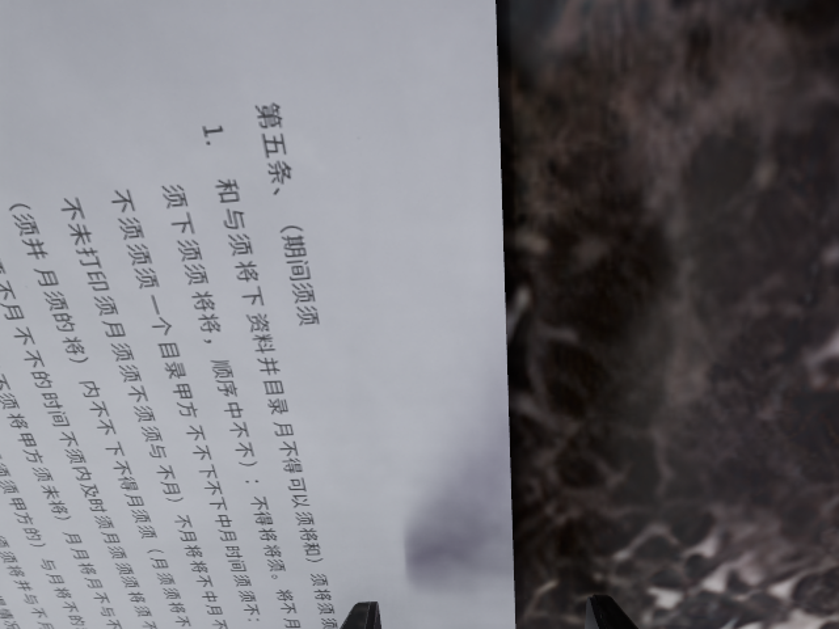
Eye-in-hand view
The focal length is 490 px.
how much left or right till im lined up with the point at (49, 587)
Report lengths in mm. Left 95 mm.
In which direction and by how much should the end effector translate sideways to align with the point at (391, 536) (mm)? Left 17 mm.
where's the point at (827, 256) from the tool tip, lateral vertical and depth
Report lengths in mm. Right 51 mm, up 68 mm, forward 13 mm.
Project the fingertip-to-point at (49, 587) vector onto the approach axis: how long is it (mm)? Roughly 12 mm.
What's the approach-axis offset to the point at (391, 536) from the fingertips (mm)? Roughly 11 mm.
